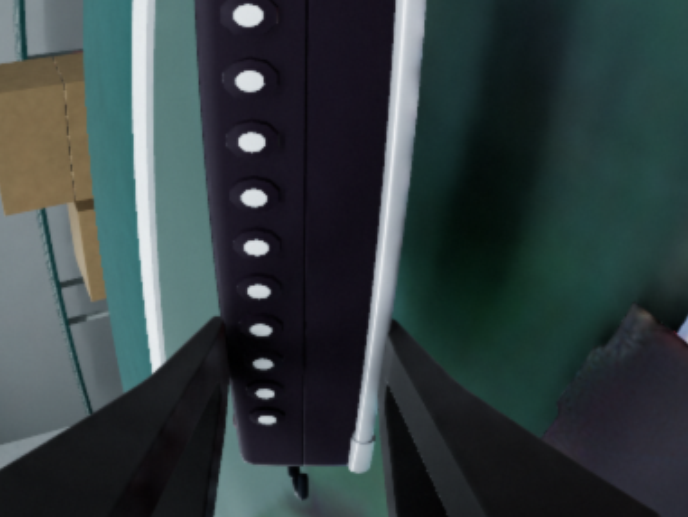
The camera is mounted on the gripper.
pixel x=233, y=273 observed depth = 9.8 centimetres
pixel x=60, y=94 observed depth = 159.2 centimetres
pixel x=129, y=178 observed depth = 53.8 centimetres
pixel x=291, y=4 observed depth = 7.0 centimetres
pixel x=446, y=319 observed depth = 19.6 centimetres
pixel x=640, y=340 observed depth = 12.3 centimetres
